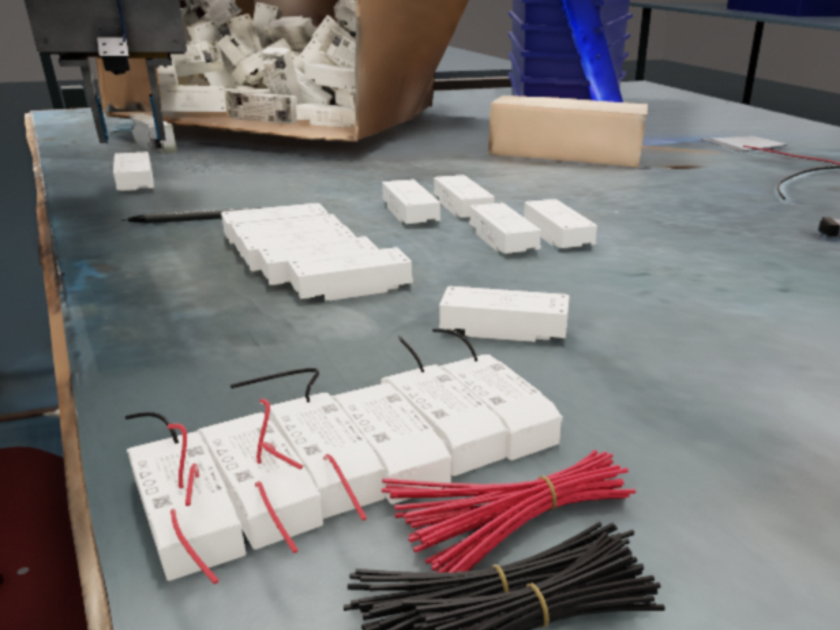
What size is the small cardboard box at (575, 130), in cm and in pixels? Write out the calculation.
Real size ≈ 21.5 cm
Edges: (489, 125), (643, 135)
Size in the image = √((643 - 489)² + (135 - 125)²) = 154 px
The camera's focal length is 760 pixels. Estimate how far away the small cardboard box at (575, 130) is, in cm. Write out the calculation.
Distance from the camera = focal length × real size / size in the image = 760 × 21.5 / 154 = 106.1 cm
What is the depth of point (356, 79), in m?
0.98
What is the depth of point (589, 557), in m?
0.33
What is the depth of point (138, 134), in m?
1.04
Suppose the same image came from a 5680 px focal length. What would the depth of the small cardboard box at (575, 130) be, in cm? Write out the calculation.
Distance from the camera = focal length × real size / size in the image = 5680 × 21.5 / 154 = 793.0 cm
